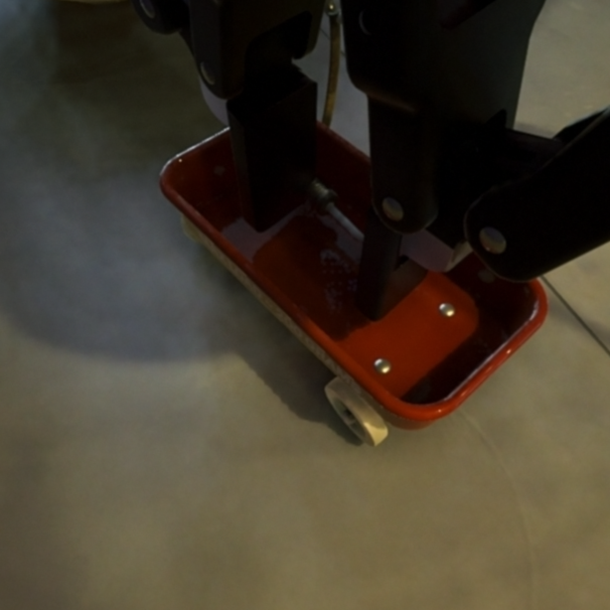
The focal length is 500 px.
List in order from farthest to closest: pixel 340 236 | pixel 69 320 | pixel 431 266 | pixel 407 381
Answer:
pixel 69 320
pixel 340 236
pixel 407 381
pixel 431 266

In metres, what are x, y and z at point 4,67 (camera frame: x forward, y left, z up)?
(0.252, 0.144, 0.114)

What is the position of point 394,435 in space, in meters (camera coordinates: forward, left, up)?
(0.140, -0.026, -0.037)

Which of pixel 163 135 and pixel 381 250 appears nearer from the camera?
pixel 381 250

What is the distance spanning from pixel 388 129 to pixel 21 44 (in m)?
0.263

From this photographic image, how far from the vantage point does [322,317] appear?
0.132 m

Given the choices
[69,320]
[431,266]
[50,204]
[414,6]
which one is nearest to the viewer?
[414,6]

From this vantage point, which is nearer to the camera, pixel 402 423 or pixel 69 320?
pixel 402 423

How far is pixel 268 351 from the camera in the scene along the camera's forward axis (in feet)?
0.516

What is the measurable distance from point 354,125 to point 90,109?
0.384ft

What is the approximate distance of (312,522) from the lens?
0.129 m

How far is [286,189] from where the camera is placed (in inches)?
5.31

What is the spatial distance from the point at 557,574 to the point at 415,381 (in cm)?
5.9

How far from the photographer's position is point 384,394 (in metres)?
0.101

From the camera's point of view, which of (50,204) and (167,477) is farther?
(50,204)

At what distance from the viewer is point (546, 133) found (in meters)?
0.199

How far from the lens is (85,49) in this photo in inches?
10.04

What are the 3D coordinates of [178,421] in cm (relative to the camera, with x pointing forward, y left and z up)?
(14.7, 3.7, -3.5)

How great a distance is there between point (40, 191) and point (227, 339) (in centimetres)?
10.6

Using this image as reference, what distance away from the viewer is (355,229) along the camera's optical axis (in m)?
0.137

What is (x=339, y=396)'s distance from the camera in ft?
0.415

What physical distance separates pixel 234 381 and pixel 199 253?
0.173 feet

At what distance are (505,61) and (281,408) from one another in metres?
0.105
